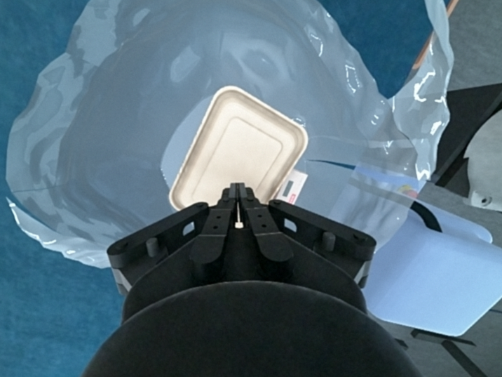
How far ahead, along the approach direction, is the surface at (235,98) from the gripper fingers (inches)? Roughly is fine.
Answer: ~2 inches.
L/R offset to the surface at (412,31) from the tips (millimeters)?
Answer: Right 216 millimeters.
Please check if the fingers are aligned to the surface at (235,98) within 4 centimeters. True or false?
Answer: False.
